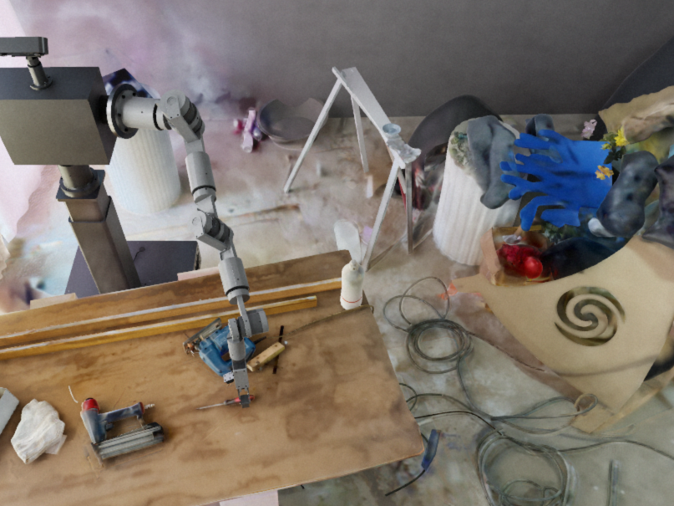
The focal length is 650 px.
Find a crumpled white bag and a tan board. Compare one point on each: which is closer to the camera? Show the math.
Crumpled white bag: pixel (32, 430), depth ≈ 205.5 cm
Tan board: pixel (613, 381), depth ≈ 286.6 cm
Depths: 205.5 < 286.6
Closer to the camera: crumpled white bag
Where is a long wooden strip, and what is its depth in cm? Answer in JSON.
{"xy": [103, 335], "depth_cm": 222.0}
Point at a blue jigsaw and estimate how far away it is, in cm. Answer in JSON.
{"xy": [208, 337], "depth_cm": 219.5}
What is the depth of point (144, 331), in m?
2.241
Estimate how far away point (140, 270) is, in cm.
298.8
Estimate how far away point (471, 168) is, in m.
3.036
